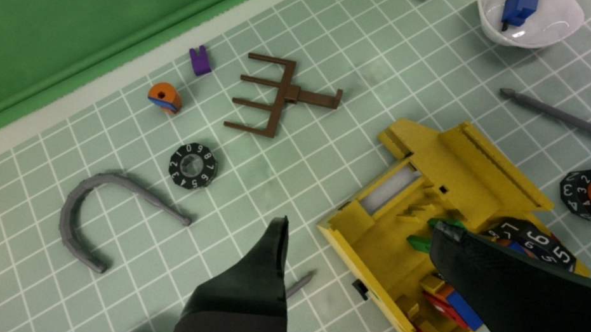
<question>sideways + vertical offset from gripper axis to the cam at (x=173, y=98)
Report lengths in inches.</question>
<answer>Left: 7.6 in / up: 2.5 in</answer>
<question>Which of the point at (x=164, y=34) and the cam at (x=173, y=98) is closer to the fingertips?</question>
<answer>The cam at (x=173, y=98)</answer>
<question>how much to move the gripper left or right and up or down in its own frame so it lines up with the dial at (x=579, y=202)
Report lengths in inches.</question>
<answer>Right: 12.9 in / down: 2.2 in</answer>
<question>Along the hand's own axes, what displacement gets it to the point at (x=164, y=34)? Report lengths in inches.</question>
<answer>Left: 9.5 in / up: 6.5 in / forward: 11.9 in</answer>
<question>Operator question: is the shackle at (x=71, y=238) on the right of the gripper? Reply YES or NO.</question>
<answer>NO</answer>
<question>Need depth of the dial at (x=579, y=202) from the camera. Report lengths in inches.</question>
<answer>10.3 in</answer>
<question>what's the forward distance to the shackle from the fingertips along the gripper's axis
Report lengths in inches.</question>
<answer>5.1 in</answer>
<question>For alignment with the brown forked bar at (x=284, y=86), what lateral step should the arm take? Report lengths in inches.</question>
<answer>Left: 1.5 in</answer>
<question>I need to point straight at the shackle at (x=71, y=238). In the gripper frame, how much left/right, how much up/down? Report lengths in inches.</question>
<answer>Left: 12.9 in / down: 4.6 in</answer>
